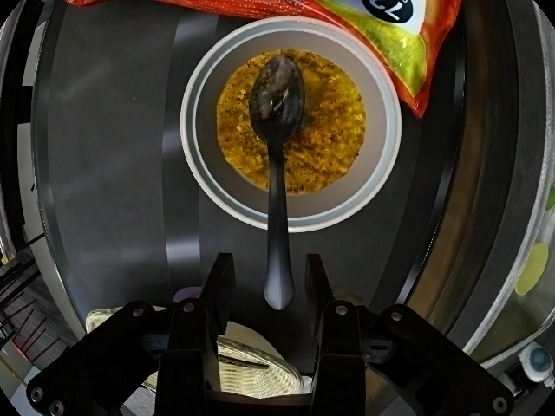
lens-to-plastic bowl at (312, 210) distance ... 5 in
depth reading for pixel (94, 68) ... 5 in
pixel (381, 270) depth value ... 7 in
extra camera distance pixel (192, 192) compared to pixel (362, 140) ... 1 in
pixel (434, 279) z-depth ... 10 in
